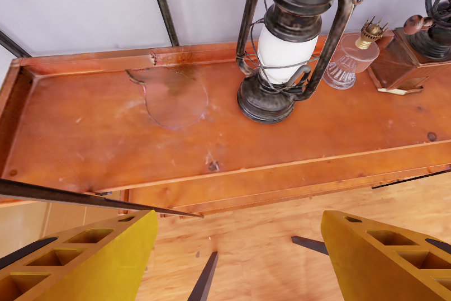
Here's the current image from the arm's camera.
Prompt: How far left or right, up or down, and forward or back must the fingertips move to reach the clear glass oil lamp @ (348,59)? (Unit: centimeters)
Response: 19.5 centimetres right; 8.0 centimetres up; 28.6 centimetres forward

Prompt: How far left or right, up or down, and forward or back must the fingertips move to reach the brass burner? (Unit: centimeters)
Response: 21.6 centimetres right; 11.8 centimetres up; 27.1 centimetres forward

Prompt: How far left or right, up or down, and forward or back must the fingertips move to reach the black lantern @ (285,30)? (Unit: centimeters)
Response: 5.3 centimetres right; 10.7 centimetres up; 16.7 centimetres forward

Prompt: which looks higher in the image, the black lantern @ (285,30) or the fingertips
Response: the black lantern @ (285,30)

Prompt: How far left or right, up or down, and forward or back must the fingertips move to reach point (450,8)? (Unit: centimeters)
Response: 31.0 centimetres right; 14.7 centimetres up; 25.4 centimetres forward

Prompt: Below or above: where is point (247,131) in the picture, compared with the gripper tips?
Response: above

